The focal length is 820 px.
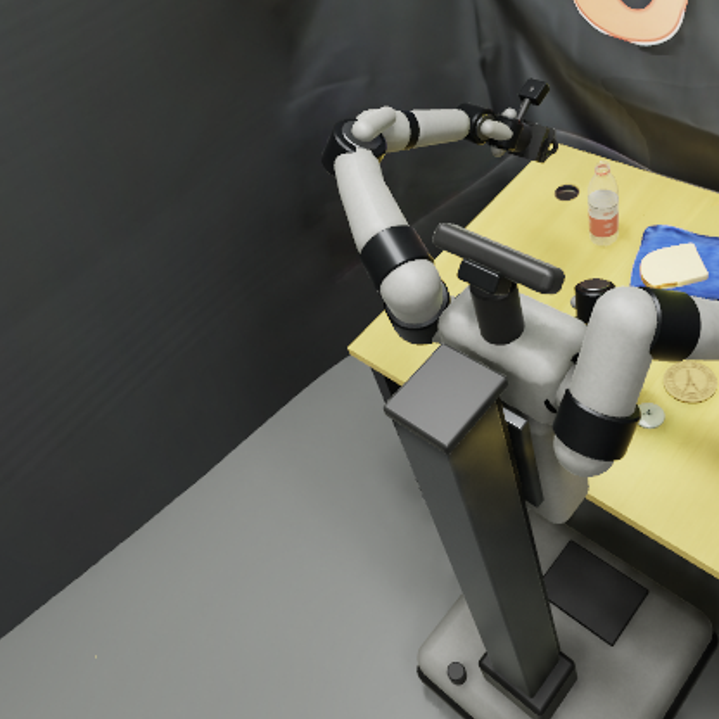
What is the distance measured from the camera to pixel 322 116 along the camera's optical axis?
7.203 feet

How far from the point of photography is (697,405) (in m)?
1.538

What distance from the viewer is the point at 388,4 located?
1.969 m

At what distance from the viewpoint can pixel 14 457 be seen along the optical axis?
84.41 inches

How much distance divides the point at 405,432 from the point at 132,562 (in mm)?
1675

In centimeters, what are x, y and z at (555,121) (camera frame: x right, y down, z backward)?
(52.0, -63.1, -213.3)

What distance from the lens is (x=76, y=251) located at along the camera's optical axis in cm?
193.5

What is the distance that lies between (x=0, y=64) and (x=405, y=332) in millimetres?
1018

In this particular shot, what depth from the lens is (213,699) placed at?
87.01 inches

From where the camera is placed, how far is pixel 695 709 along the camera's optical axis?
1.921m

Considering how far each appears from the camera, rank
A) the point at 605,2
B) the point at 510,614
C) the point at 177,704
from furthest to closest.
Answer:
the point at 177,704 → the point at 605,2 → the point at 510,614

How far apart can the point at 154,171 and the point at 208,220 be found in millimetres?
237

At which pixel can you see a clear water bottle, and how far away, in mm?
(597, 197), 1708 mm

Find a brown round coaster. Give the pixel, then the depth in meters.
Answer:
[683, 386], 1.563 meters

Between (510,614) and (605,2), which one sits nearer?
(510,614)

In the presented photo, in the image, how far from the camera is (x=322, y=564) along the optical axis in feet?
7.730

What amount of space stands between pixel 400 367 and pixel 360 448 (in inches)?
32.62

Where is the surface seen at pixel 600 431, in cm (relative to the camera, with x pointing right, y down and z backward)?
(29.2, 8.3, -102.2)

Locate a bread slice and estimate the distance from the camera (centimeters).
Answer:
(690, 270), 167.4 centimeters

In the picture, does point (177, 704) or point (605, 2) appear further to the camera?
point (177, 704)
